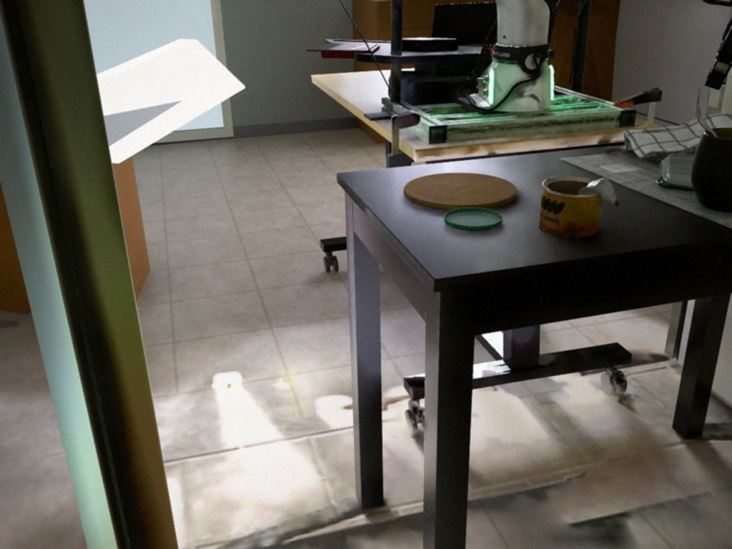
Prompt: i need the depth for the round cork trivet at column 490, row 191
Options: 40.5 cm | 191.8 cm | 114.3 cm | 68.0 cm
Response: 114.3 cm

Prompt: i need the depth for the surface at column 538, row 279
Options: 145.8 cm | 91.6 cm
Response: 91.6 cm

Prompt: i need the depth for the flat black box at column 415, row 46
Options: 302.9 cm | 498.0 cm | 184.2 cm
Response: 184.2 cm

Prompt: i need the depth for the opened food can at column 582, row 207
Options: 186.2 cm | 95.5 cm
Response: 95.5 cm

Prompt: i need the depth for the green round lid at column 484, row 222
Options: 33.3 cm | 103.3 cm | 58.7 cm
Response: 103.3 cm

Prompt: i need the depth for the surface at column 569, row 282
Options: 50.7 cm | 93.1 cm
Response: 93.1 cm

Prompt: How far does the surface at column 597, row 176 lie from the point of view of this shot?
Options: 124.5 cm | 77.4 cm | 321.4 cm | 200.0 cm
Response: 124.5 cm

